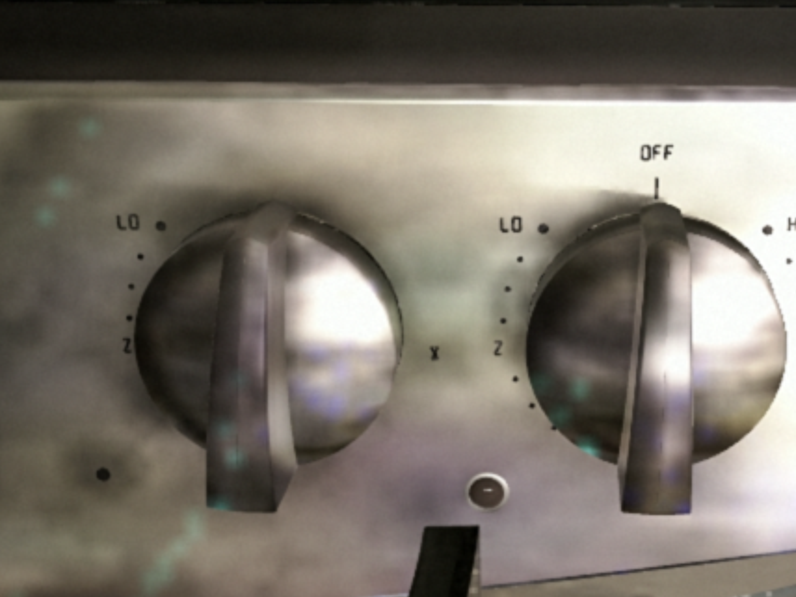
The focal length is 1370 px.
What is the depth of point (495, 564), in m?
0.299
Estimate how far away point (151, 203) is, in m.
0.271
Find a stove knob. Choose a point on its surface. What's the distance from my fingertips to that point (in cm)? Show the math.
Where the fingertips would meet: pixel (638, 579), depth ≈ 18.8 cm
Stove knob: pixel (253, 335), depth ≈ 24.2 cm
Ahead = object depth - fingertip depth = 24.2 - 18.8 = 5.4 cm
Right of the fingertips ≈ -6.6 cm
Down from the fingertips ≈ -3.1 cm
Distance = √(ahead² + right² + down²) = √(5.4² + (-6.6)² + (-3.1)²) = 9.1 cm
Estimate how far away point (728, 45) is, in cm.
26.9
